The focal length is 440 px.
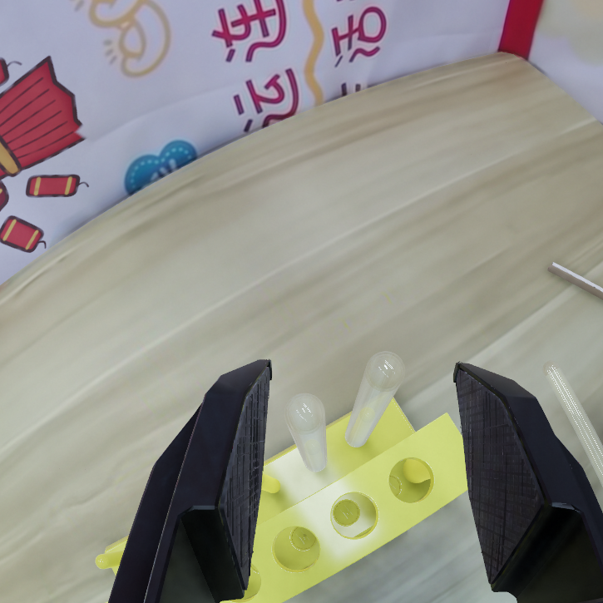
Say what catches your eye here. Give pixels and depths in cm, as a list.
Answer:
- clear test tube (555, 372): 28.9 cm

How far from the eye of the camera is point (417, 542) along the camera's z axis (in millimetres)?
255

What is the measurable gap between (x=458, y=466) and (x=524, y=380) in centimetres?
14.6

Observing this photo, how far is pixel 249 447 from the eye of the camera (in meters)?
0.08

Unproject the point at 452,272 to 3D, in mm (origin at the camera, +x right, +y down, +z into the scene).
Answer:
(121, -26, 344)

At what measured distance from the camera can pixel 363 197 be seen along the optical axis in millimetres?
381

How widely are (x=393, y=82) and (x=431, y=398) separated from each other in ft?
1.17

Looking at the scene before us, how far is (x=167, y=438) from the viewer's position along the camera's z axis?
11.65 inches

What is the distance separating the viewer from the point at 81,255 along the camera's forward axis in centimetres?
37.2

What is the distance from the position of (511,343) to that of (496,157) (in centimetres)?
20.1

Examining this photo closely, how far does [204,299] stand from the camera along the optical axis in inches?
13.51

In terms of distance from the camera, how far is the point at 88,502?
0.28 meters

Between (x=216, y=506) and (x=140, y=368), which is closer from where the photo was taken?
(x=216, y=506)

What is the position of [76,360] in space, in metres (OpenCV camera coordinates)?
(-0.183, 0.042, 0.327)

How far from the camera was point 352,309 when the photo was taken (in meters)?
0.33

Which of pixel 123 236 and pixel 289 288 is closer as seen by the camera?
pixel 289 288

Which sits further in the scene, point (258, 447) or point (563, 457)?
point (258, 447)

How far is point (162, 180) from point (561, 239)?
14.78 inches
